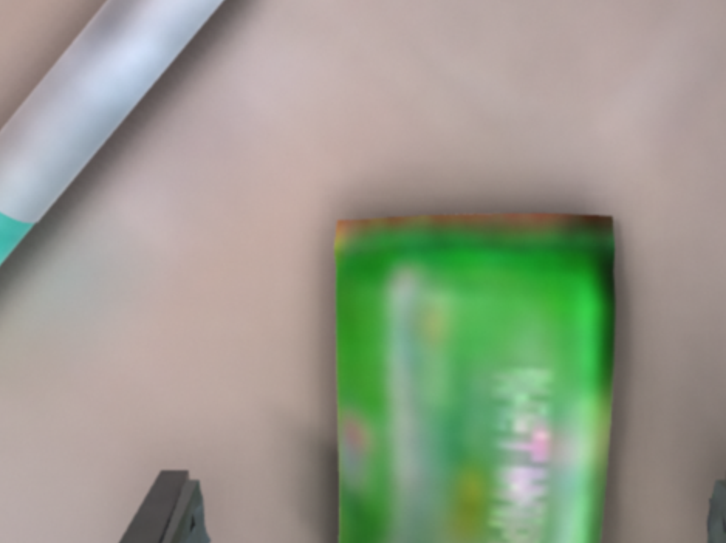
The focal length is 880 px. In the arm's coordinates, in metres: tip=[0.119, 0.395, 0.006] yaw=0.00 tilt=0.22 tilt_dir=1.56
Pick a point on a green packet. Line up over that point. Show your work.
Green packet: at (440, 321)
Spot straight below the gripper: (452, 462)
Offset right in the image ≈ -0.002 m
Offset up in the image ≈ 0.027 m
Image right, in the arm's axes = (cos(yaw), sin(yaw)) = (cos(0.00), sin(0.00)) = (1.000, 0.000)
Image up, in the arm's axes = (-sin(yaw), cos(yaw)) = (0.000, 1.000)
Move = offset right × image right + offset up × image up = -0.002 × (1.000, 0.000) + 0.027 × (0.000, 1.000) = (-0.002, 0.027) m
New position = tip + move = (0.119, 0.395) + (-0.002, 0.027) = (0.117, 0.422) m
Length of the move = √((-0.002)² + 0.027²) = 0.027 m
Lined up before the move (within 0.02 m)? 0.027 ≥ 0.02, so no
